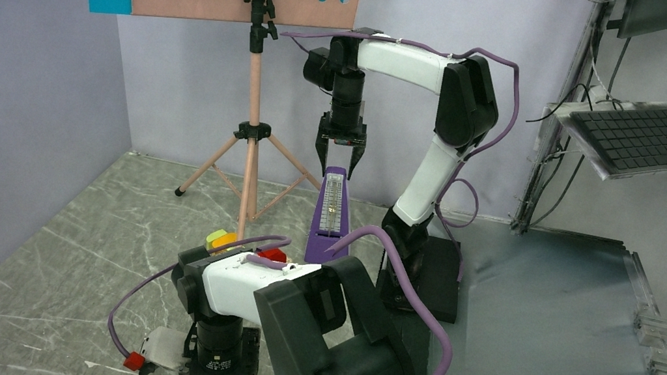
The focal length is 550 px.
**Question:** Distance of the computer keyboard @ [622, 142] from the lens?
a: 969.6 centimetres
b: 95.3 centimetres
c: 447.5 centimetres
d: 206.5 centimetres
**Answer:** b: 95.3 centimetres

**Question:** Between pixel [407, 128] and pixel [415, 208], which is further from where the shot was taken?
a: pixel [415, 208]
b: pixel [407, 128]
**Answer:** b: pixel [407, 128]

**Question:** From this vantage point, how far off is the pink music stand @ [321, 18]?
a: 358.8 centimetres
b: 191.8 centimetres
c: 102.5 centimetres
d: 671.2 centimetres
**Answer:** c: 102.5 centimetres

**Question:** Which is further off, pixel [405, 241] or pixel [323, 280]?
a: pixel [405, 241]
b: pixel [323, 280]
**Answer:** a: pixel [405, 241]

